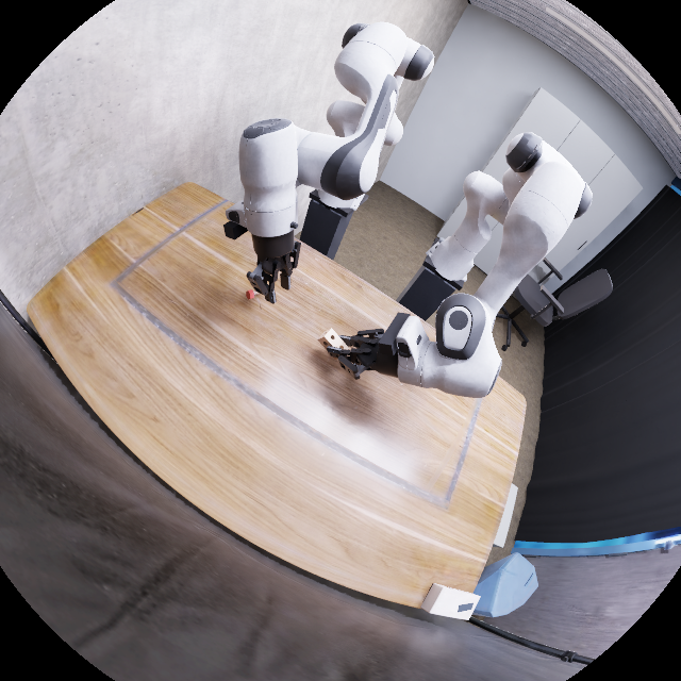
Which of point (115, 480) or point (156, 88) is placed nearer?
point (115, 480)

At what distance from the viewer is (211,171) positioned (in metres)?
0.917

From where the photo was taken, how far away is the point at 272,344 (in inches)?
25.57

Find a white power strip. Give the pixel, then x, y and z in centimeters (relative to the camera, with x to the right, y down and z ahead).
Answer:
[467, 601], at (30.2, 62.0, 41.2)

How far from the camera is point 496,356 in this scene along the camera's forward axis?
418 mm

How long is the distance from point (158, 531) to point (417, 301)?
1084mm

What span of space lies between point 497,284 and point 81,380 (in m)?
0.930

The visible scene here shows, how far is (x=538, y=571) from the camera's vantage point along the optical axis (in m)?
1.024

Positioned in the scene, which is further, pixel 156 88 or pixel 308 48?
pixel 308 48

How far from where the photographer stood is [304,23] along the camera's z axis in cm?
59.5

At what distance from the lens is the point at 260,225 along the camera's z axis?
397 millimetres

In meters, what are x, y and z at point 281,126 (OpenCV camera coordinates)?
(-0.079, -0.285, 0.293)

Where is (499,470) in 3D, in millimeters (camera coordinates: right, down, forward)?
(458, 376, 661)

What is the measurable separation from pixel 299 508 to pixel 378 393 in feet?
1.066

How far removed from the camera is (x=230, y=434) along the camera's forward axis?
1.717ft

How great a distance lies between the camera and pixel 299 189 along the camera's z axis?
1.658 metres

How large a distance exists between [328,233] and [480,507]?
1067 millimetres

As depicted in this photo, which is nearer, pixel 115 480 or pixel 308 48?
pixel 115 480
